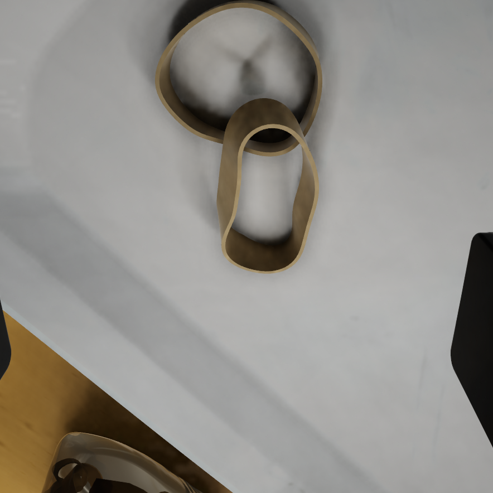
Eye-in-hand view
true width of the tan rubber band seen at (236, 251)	3 cm
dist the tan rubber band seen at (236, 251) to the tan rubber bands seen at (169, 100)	5 cm
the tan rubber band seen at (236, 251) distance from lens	15 cm
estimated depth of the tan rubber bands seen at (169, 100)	13 cm
